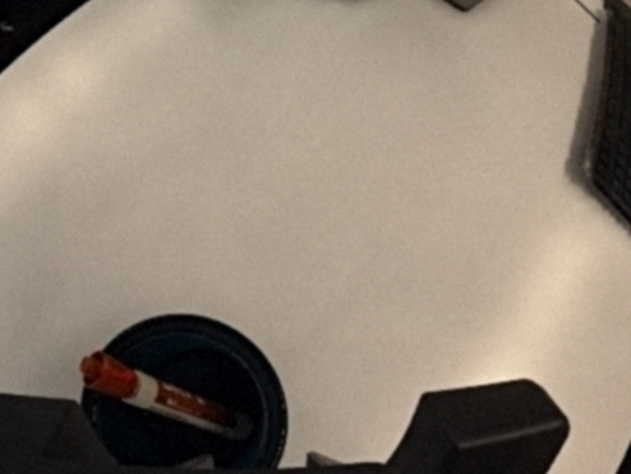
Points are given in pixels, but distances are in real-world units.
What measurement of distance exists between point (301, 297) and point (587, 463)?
12.02 inches

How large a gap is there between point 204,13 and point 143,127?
0.518 ft

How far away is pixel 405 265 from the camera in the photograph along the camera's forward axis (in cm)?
30.9

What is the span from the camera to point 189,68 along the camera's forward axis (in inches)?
13.79

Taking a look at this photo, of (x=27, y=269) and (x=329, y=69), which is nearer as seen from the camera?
(x=27, y=269)

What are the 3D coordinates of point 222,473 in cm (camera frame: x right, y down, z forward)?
(-0.9, 2.3, 3.4)

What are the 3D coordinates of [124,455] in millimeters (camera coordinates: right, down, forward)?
(-99, 114, 175)

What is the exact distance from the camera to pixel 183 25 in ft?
1.22

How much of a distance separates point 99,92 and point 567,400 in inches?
20.01

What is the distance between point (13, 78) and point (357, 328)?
16.87 inches

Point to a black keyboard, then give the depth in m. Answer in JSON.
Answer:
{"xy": [628, 76], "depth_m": 0.423}

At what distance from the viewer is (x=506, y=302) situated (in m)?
0.31

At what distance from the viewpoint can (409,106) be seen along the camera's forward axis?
0.36 m

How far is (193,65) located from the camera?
0.35 meters

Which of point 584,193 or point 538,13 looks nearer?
point 584,193

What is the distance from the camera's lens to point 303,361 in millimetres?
275

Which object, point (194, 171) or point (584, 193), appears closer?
point (194, 171)

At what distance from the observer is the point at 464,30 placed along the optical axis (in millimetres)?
420
